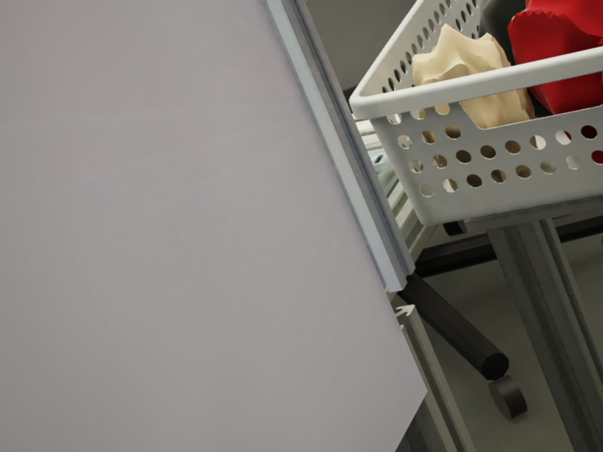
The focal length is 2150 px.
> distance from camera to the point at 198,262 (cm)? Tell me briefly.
I'd estimate 123 cm.
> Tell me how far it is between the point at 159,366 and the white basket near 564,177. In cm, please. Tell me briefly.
Best guess: 37 cm.
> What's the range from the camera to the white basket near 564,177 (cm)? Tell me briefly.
It's about 142 cm away.
